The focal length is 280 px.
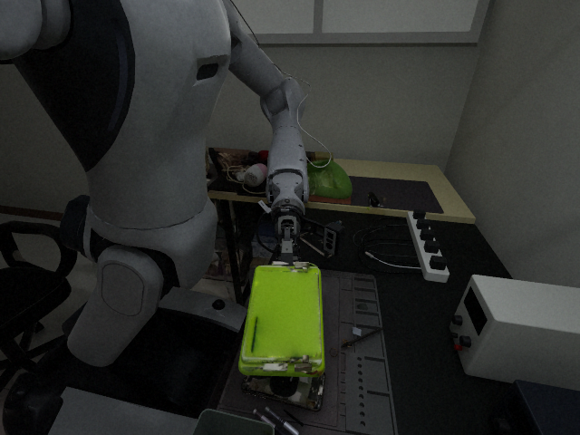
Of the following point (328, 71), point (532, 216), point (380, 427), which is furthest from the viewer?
point (328, 71)

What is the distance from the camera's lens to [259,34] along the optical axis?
4.383ft

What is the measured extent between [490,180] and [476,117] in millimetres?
348

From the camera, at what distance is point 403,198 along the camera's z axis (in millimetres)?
1099

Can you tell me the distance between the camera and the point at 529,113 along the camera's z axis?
32.77 inches

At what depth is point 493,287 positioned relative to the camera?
49.3 centimetres

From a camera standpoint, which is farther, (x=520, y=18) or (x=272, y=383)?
(x=520, y=18)

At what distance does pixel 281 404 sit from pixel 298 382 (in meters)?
0.04

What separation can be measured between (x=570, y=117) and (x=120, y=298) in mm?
1135

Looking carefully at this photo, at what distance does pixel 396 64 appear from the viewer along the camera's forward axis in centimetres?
130.2

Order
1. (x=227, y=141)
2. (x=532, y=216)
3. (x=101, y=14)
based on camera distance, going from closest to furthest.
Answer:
(x=101, y=14)
(x=532, y=216)
(x=227, y=141)

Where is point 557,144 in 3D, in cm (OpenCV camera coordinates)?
(68.5, -18.7, 70.8)

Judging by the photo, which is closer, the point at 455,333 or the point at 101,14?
the point at 101,14

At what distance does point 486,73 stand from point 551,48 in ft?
1.30

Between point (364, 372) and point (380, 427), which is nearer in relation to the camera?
point (380, 427)

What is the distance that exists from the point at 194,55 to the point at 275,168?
1.177ft

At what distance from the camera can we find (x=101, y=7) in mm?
286

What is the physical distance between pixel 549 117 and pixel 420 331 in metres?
0.68

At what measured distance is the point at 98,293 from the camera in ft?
1.96

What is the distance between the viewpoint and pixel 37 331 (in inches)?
53.92

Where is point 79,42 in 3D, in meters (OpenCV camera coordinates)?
(-0.227, -0.189, 0.298)

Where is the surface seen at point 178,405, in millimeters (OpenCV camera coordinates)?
(-350, 588, 864)

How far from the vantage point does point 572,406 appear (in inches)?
14.45
